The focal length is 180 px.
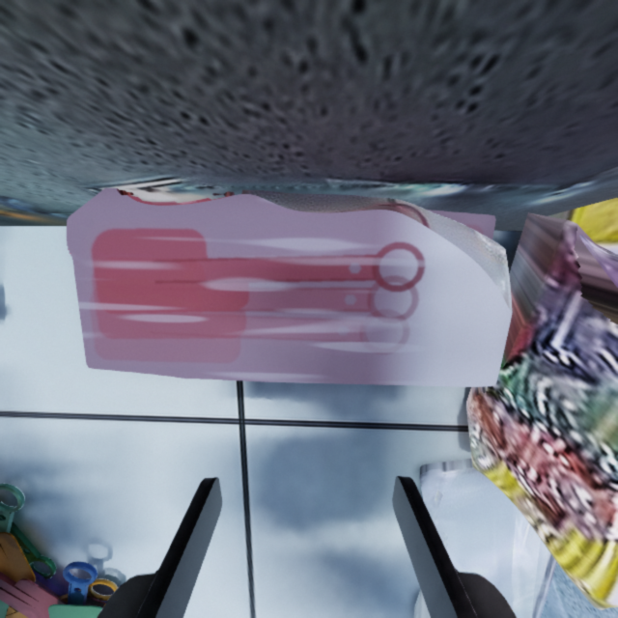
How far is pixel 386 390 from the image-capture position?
0.162 meters

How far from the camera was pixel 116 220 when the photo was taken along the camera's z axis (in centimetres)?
11.5

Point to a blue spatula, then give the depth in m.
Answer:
[82,585], 0.189 m

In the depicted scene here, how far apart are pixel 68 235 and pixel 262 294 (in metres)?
0.131

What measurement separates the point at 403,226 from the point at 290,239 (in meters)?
0.072

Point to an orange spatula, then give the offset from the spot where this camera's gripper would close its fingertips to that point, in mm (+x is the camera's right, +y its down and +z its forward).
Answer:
(22, 566), offset (-304, 187, 88)

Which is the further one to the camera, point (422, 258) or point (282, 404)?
point (282, 404)

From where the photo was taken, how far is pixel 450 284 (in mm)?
117

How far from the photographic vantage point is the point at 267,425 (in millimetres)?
171

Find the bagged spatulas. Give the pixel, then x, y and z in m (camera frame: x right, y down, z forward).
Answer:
(294, 290), at (-0.009, -0.012, 0.119)

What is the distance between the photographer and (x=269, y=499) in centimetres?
18.6

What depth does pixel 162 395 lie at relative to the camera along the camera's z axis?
168mm

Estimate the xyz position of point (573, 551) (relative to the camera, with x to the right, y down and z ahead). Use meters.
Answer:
(0.141, 0.130, 0.096)

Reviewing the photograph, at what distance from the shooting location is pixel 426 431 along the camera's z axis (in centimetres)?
16.8

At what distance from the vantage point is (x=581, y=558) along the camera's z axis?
9.3cm

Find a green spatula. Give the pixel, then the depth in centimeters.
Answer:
(20, 498), 18.0 centimeters

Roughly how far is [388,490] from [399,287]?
0.679ft

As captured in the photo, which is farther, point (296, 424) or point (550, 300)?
point (296, 424)

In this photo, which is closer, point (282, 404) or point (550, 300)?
point (550, 300)

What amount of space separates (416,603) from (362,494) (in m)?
0.160

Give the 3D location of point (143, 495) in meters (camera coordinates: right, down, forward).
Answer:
(-0.174, 0.196, 0.189)
